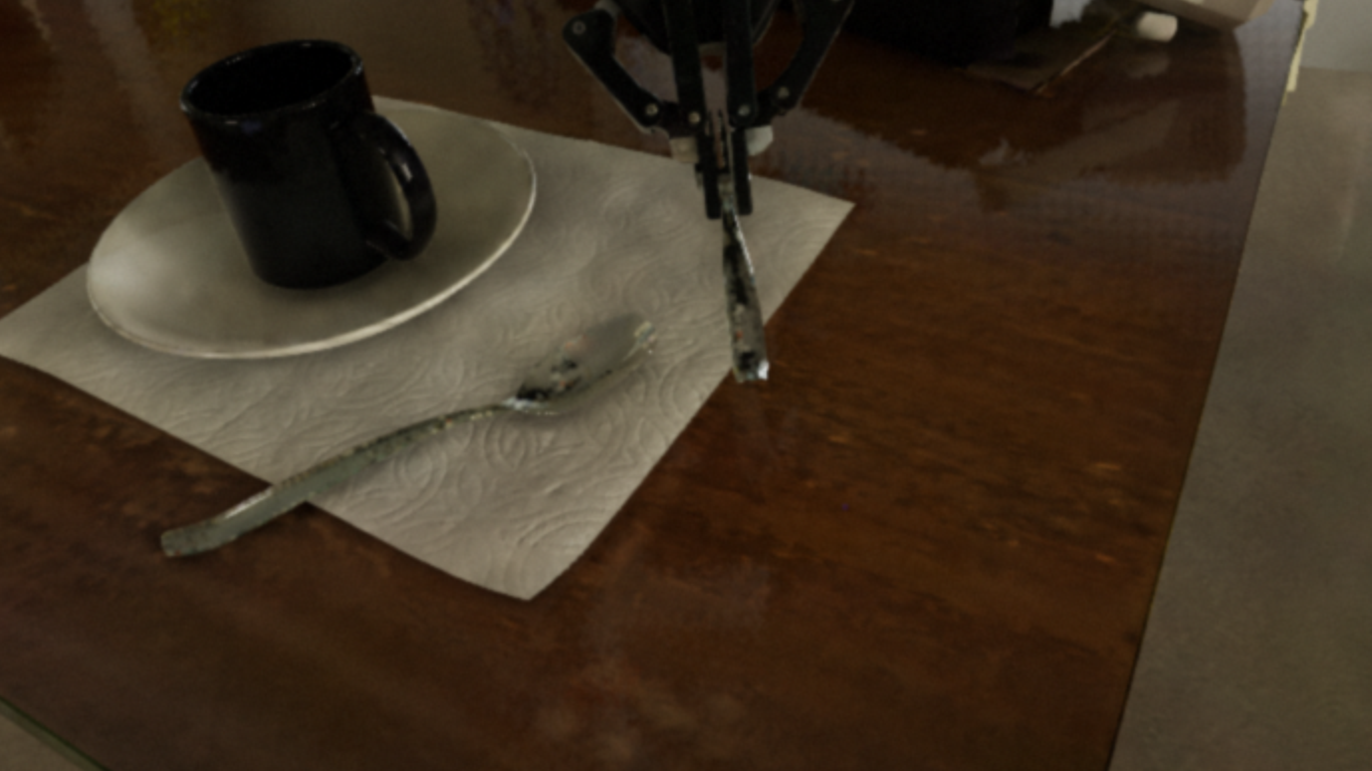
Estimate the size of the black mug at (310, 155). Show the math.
Actual span ≈ 12.3 cm
Edge pixels: (263, 44), (362, 277)
Span in pixels = √((362 − 263)² + (277 − 44)²) = 253 px
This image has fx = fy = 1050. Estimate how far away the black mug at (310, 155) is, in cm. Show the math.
Depth = focal length × actual span / span in pixels = 1050 × 12.3 / 253 = 51.0 cm
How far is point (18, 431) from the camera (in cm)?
46.6
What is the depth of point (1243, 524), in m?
1.323
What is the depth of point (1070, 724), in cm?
31.3
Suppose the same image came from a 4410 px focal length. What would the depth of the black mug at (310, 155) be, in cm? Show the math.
Depth = focal length × actual span / span in pixels = 4410 × 12.3 / 253 = 214.4 cm
